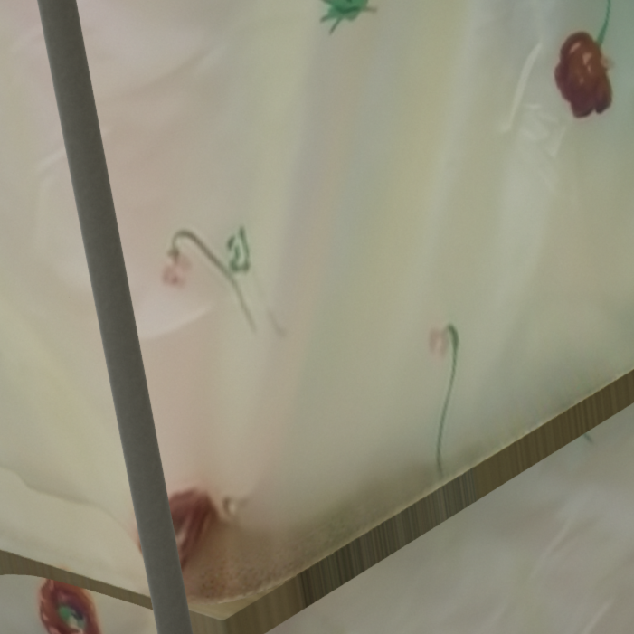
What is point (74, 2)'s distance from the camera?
127.4 cm

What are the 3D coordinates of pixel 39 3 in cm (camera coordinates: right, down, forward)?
(-14.3, -16.1, 127.2)

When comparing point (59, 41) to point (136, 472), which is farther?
point (136, 472)

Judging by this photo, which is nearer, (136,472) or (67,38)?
(67,38)

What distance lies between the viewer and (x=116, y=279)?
4.335ft

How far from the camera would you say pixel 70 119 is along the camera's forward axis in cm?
129.0

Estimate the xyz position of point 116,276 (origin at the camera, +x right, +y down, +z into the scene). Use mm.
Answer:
(-107, -22, 1321)

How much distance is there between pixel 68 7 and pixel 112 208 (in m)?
0.111

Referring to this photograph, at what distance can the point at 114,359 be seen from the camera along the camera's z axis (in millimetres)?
1337

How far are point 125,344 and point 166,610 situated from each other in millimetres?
161

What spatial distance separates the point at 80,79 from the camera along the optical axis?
1.283 m

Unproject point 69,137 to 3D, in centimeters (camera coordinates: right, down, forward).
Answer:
(-13.0, -9.4, 129.4)

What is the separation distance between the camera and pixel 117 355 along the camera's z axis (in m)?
1.335

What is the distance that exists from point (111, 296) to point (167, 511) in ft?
0.433

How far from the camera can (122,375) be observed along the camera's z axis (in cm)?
133.9

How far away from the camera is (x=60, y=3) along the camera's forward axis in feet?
4.159

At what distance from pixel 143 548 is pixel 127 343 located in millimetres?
124

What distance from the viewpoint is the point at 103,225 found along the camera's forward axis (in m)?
1.310

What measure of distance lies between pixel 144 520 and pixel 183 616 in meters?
0.064

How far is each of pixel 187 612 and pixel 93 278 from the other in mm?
207
